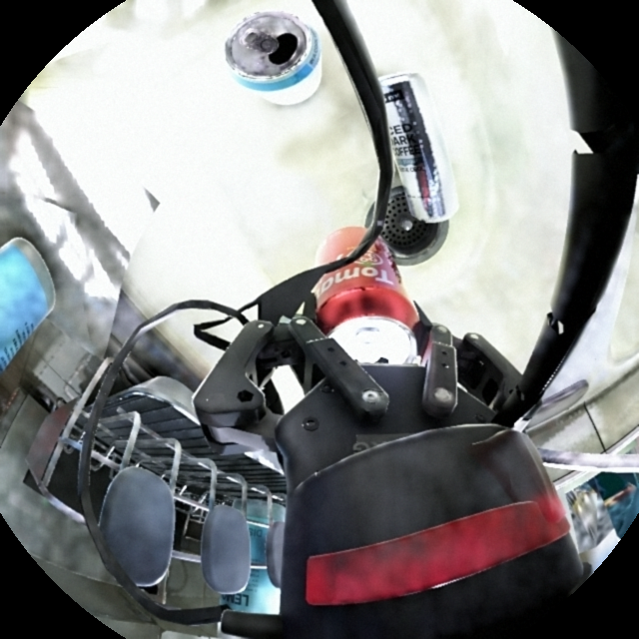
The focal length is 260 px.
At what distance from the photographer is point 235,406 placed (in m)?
0.073

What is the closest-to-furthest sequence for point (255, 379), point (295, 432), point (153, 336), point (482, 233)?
1. point (295, 432)
2. point (255, 379)
3. point (153, 336)
4. point (482, 233)

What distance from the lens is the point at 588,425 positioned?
0.606ft

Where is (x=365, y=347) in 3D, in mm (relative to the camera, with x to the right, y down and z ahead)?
(24, 15, 133)

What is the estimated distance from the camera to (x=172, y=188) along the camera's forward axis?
193 mm

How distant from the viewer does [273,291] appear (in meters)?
0.146

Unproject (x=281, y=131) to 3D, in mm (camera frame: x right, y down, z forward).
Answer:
(-41, -199, 220)

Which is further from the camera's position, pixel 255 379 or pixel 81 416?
pixel 81 416

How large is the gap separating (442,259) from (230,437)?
33.1cm

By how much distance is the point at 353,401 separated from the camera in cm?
7.6

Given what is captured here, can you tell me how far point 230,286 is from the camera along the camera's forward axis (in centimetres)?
24.4

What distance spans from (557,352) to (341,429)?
60mm

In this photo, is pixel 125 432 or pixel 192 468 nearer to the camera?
pixel 125 432

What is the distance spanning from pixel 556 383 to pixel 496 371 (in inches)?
6.71

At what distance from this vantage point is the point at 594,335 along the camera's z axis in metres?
0.136

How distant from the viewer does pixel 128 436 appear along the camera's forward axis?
9.38 inches

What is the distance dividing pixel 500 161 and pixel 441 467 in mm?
306
